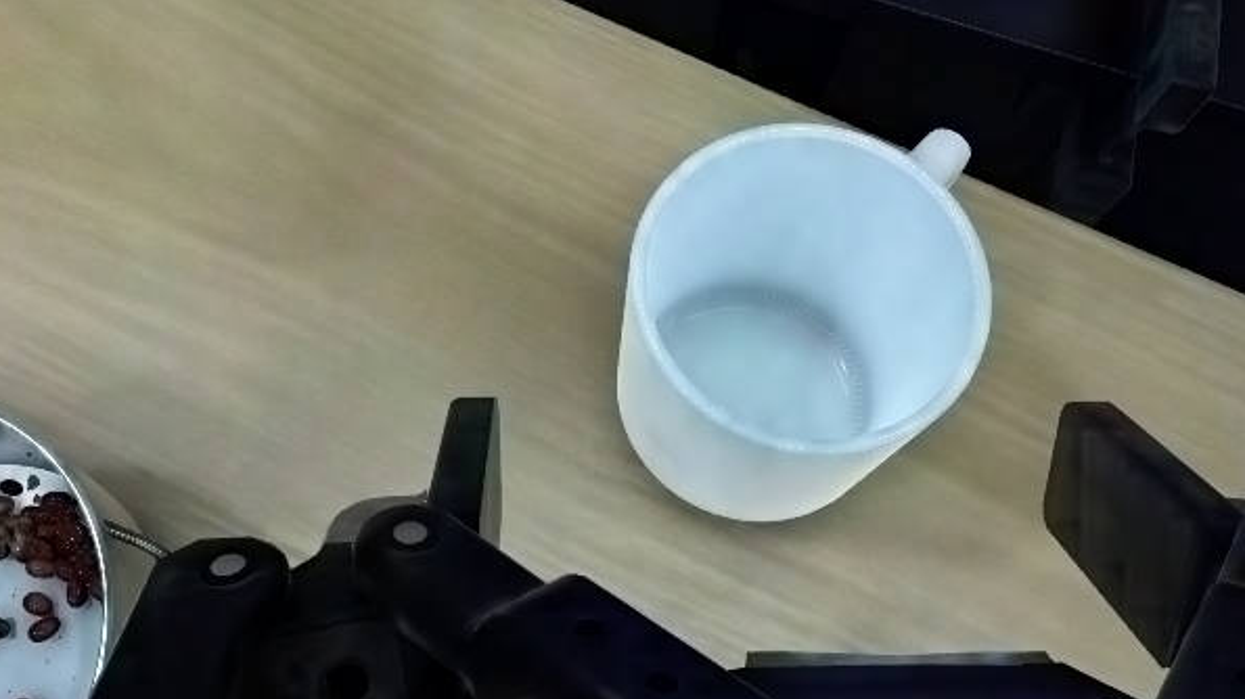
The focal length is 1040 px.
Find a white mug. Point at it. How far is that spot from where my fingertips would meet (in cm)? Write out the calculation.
Where the fingertips would meet: pixel (759, 417), depth ≈ 17.2 cm
White mug: pixel (848, 310), depth ≈ 29.6 cm
Forward = object depth - fingertip depth = 29.6 - 17.2 = 12.4 cm
Right of the fingertips ≈ 4.7 cm
Down from the fingertips ≈ -2.2 cm
Straight-line distance = √(forward² + right² + down²) = √(12.4² + 4.7² + (-2.2)²) = 13.4 cm
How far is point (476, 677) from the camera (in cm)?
9.6
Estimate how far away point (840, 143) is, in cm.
23.7
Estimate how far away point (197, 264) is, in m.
0.322
